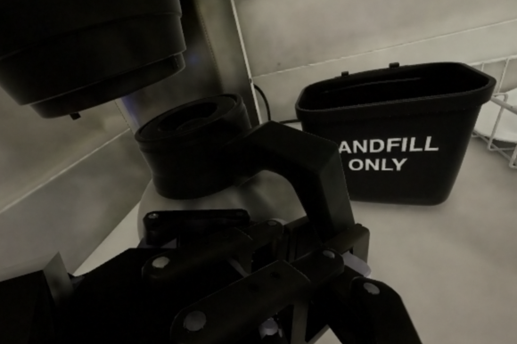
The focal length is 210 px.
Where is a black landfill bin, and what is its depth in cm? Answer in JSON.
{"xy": [384, 118], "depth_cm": 23.0}
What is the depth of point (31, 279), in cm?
3.8
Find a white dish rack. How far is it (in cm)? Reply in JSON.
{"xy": [512, 110], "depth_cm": 25.7}
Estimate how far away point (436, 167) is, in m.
0.24
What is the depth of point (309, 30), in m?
0.50
